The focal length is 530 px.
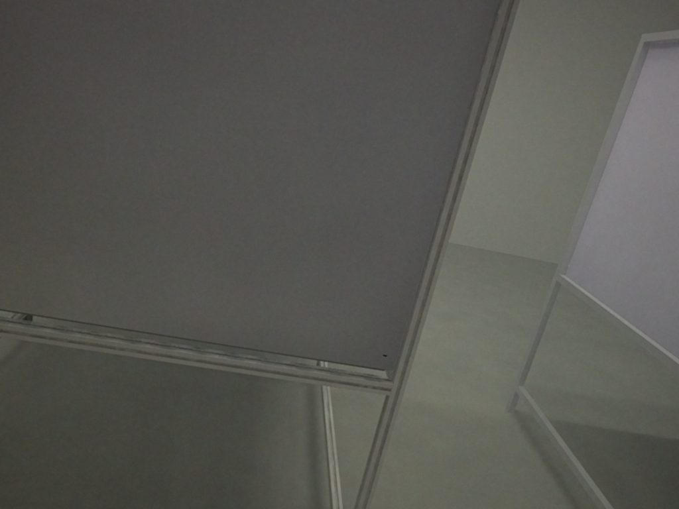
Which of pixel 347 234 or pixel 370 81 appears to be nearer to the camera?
pixel 370 81

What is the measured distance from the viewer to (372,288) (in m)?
1.123

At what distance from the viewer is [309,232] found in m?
1.073

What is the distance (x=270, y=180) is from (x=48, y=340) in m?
0.550

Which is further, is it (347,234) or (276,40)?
(347,234)

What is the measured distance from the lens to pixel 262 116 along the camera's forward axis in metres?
0.994

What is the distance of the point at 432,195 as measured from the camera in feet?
3.504

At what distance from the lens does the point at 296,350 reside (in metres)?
1.155

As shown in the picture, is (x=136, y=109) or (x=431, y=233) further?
(x=431, y=233)

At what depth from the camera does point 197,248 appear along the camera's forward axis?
106.5cm

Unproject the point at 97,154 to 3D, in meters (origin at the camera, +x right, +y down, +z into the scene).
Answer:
(-0.451, -0.186, 0.993)

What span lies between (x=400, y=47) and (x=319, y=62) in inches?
5.99

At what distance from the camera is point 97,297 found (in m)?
1.082

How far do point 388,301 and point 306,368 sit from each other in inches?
8.98

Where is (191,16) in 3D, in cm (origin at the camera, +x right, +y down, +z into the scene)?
(-25.9, -41.7, 93.2)

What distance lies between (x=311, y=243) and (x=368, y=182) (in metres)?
0.168

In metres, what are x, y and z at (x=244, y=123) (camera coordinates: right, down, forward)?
(-0.178, -0.245, 0.996)

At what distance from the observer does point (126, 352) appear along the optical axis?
1.086m

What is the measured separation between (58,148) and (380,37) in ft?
2.059

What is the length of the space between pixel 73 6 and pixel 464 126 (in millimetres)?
725

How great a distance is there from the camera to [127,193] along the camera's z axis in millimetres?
1021
